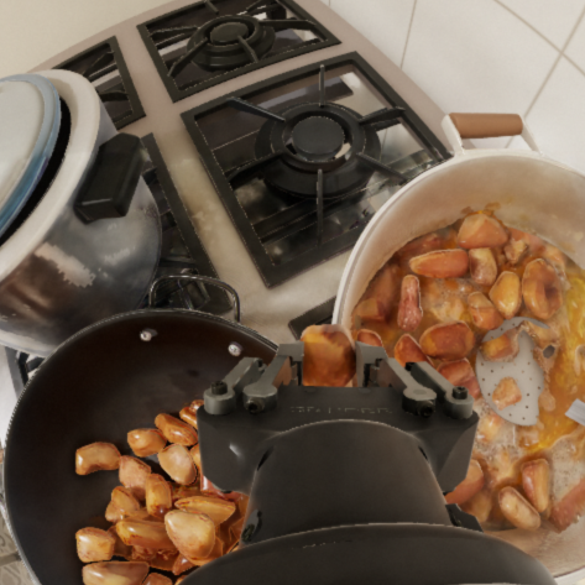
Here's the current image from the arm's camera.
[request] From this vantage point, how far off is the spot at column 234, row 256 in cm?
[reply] 45.4
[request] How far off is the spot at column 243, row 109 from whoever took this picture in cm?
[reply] 52.6
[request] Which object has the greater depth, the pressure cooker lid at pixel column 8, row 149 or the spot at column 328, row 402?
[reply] pressure cooker lid at pixel column 8, row 149
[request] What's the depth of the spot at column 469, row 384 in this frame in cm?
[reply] 32.1
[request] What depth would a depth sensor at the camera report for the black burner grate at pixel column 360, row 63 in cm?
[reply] 54.9
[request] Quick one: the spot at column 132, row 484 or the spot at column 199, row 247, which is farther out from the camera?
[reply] spot at column 199, row 247
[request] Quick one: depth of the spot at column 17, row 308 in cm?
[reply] 25.9
